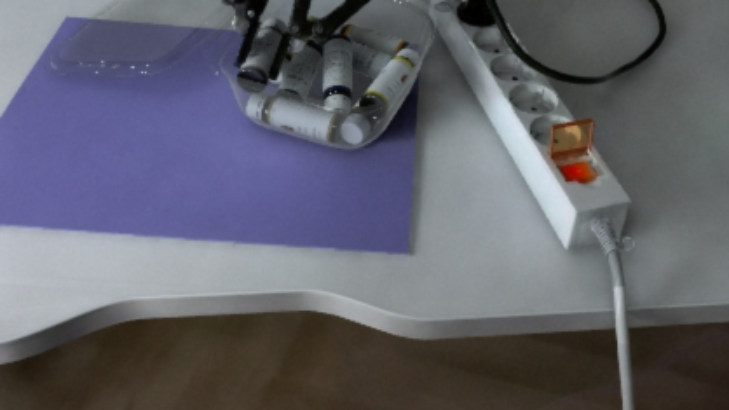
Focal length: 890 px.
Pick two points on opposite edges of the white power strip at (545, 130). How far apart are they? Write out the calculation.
Real span: about 5.8 cm
Edges: (509, 152), (571, 116)
Span in pixels = sqrt((571 - 509)^2 + (152 - 116)^2) = 72 px
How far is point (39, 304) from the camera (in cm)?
56.9
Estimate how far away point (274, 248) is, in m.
0.623
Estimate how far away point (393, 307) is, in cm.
59.2
